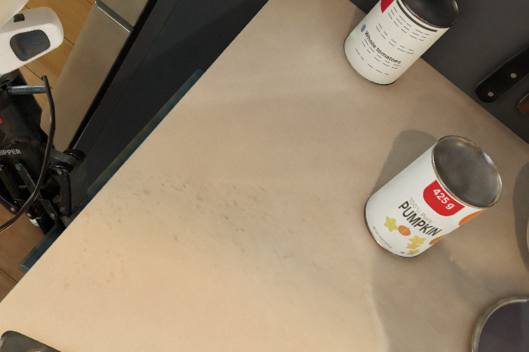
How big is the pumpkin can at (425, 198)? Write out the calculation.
Physical size ~ 13.3 cm
Endpoints: (371, 235), (489, 156)
Size in pixels = sqrt((489 - 371)**2 + (235 - 156)**2) = 142 px
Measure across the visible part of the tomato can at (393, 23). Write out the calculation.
Physical size ~ 7.3 cm
Endpoints: (375, 5), (423, 53)
Size in pixels = sqrt((423 - 375)**2 + (53 - 5)**2) = 68 px
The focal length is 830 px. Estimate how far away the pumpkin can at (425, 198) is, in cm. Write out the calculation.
Depth = focal length * physical size / size in pixels = 830 * 13.3 / 142 = 77.7 cm
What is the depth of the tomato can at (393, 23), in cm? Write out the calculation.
Depth = focal length * physical size / size in pixels = 830 * 7.3 / 68 = 89.1 cm
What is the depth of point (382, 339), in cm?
76.0
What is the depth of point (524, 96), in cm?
95.2
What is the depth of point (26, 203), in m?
0.551
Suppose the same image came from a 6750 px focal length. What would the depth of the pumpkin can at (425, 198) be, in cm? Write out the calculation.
Depth = focal length * physical size / size in pixels = 6750 * 13.3 / 142 = 632.2 cm
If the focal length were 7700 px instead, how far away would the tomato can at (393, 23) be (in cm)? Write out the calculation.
Depth = focal length * physical size / size in pixels = 7700 * 7.3 / 68 = 826.6 cm
